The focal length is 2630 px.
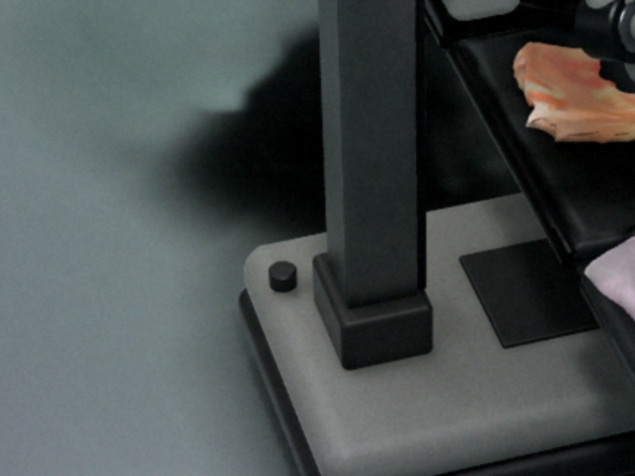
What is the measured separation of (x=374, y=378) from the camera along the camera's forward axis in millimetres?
3530

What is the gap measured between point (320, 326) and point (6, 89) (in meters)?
1.00

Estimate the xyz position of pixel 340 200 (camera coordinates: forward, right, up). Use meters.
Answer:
(3.410, 0.030, 0.048)

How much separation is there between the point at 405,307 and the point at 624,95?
0.42m

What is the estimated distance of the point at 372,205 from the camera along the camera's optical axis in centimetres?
340.7

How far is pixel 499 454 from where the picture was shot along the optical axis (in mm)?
3491

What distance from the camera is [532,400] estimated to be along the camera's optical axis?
3.49m

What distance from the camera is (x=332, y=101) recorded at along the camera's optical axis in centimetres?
334.0

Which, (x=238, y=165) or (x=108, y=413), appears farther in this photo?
(x=238, y=165)

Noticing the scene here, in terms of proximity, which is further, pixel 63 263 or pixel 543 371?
pixel 63 263

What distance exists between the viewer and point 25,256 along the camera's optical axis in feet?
13.29

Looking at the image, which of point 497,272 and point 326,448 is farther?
point 497,272

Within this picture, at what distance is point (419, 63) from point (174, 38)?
124.6 centimetres

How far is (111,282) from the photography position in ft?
13.11

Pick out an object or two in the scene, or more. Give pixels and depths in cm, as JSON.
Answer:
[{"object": "orange towel", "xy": [572, 113], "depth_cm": 352.6}]

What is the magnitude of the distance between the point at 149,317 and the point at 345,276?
539 millimetres

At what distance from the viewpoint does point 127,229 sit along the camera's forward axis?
409.1 cm

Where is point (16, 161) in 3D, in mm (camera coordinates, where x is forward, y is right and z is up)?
(4232, -482, 123)
